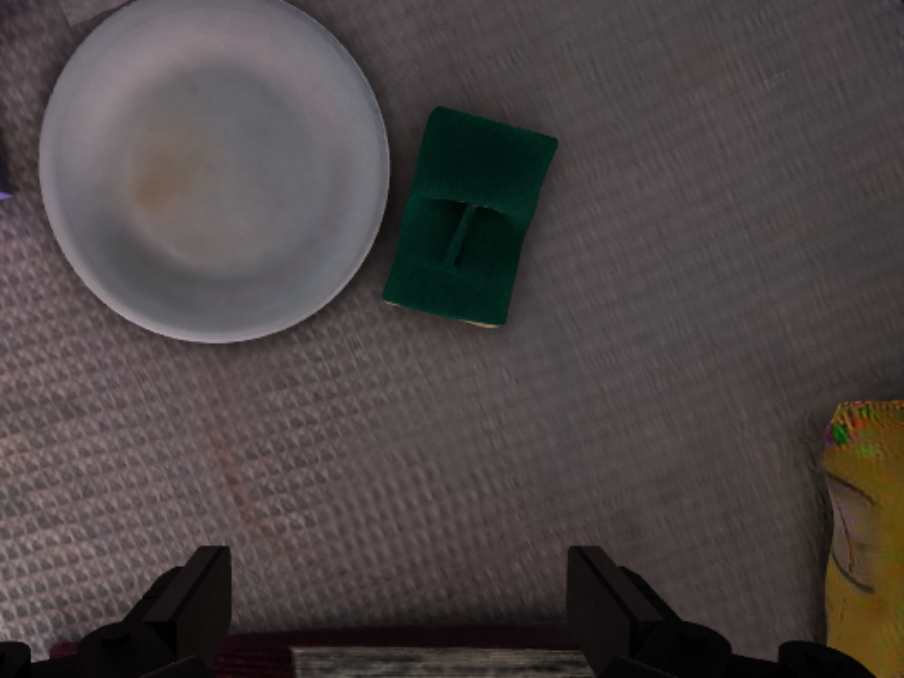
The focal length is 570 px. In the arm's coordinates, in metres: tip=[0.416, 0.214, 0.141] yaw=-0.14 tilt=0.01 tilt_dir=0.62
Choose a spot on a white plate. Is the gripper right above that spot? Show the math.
White plate: pixel (182, 160)
Where the gripper would land: (391, 435)
Error right in the image ≈ -0.107 m
Error up in the image ≈ 0.145 m
Image right, in the arm's axes = (cos(yaw), sin(yaw)) = (cos(-0.14), sin(-0.14)) = (0.990, -0.140)
Image up, in the arm's axes = (-sin(yaw), cos(yaw)) = (0.140, 0.990)
Move = error right × image right + error up × image up = -0.107 × (0.990, -0.140) + 0.145 × (0.140, 0.990) = (-0.086, 0.159) m
New position = tip + move = (0.416, 0.214) + (-0.086, 0.159) = (0.330, 0.373) m
Distance to move = √((-0.086)² + 0.159²) = 0.181 m
Lined up (within 0.02 m)? 0.181 ≥ 0.02, so no
